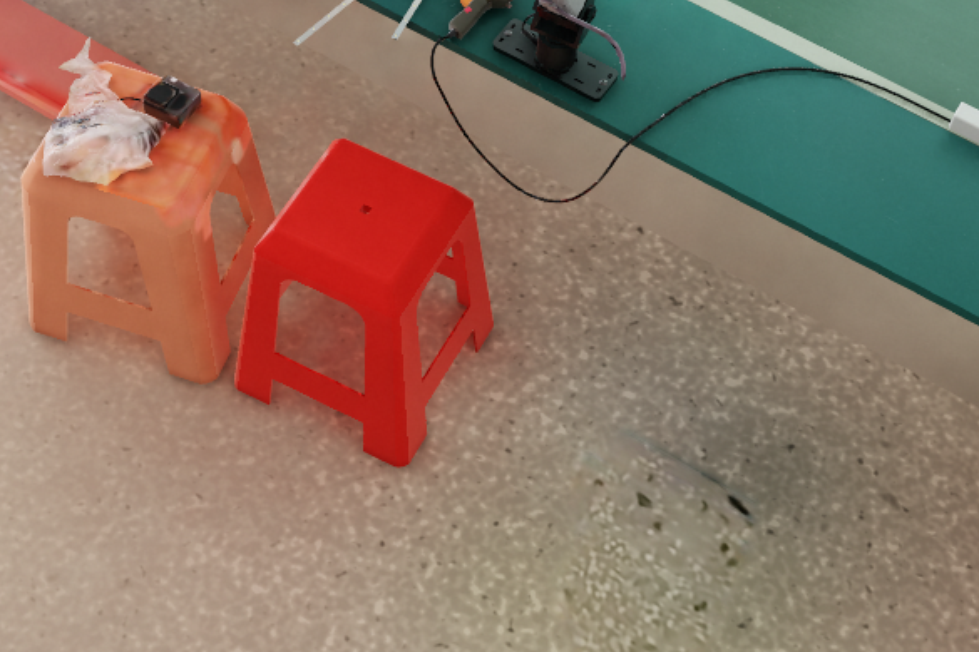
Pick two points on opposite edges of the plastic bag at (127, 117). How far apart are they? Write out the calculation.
Physical span ≈ 17.5 cm
Opposite edges: (68, 106), (170, 125)
Apparent span = √((170 - 68)² + (125 - 106)²) = 104 px
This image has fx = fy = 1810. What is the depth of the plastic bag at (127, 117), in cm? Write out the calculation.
Distance from the camera = focal length · physical span / apparent span = 1810 · 17.5 / 104 = 304.6 cm
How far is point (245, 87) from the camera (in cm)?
370.4
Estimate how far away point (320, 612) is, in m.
3.05
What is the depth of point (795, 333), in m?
3.48
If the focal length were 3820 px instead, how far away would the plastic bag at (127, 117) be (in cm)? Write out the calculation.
Distance from the camera = focal length · physical span / apparent span = 3820 · 17.5 / 104 = 642.8 cm
